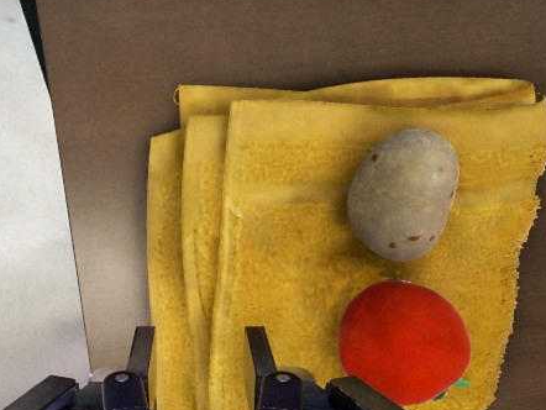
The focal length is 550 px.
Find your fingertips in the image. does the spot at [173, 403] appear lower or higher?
lower
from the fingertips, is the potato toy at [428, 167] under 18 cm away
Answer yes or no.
yes
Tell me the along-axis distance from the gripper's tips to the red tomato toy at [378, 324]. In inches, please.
about 0.3 in
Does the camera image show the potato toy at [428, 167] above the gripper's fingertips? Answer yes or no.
yes
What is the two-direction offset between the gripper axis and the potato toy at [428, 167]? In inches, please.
3.3 in right, 2.7 in up
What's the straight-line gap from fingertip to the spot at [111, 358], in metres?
about 0.078 m
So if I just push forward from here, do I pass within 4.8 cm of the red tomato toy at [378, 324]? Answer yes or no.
no
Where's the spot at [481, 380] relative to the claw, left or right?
right
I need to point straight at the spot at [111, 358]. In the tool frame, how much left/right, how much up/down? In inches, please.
1.7 in left, 1.3 in down
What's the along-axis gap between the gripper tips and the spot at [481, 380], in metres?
about 0.062 m
